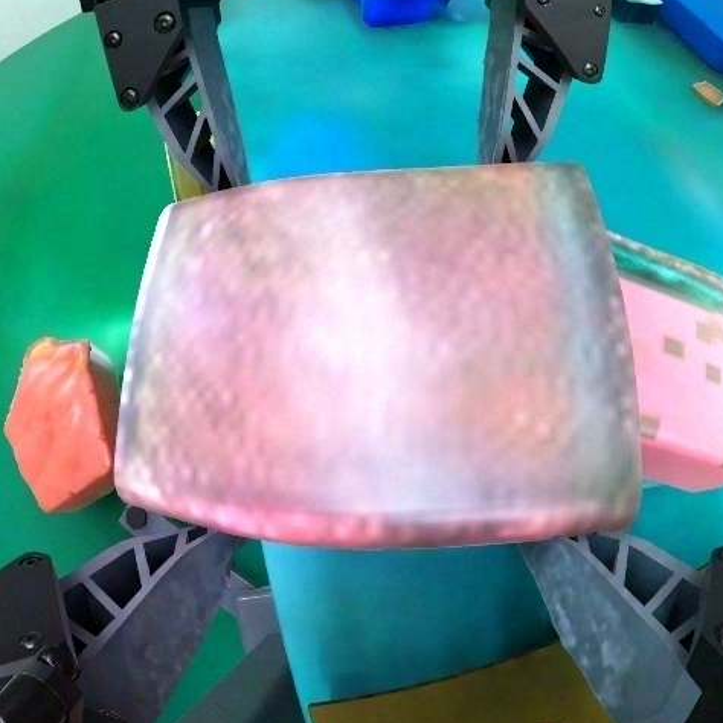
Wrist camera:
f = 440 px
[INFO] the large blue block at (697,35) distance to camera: 46.8cm
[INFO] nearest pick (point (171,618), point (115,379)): point (171,618)
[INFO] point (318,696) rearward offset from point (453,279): 15.3cm
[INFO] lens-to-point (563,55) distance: 8.5cm
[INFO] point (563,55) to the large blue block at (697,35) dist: 84.4cm
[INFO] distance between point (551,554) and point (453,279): 6.7cm
